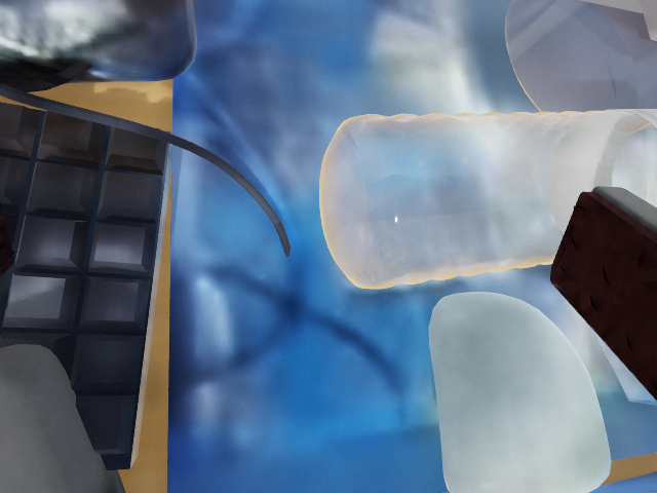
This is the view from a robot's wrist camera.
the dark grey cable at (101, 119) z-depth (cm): 14.6
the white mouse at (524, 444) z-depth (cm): 14.3
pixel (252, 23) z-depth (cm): 20.6
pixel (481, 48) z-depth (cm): 24.1
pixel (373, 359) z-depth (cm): 18.3
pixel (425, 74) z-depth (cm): 22.6
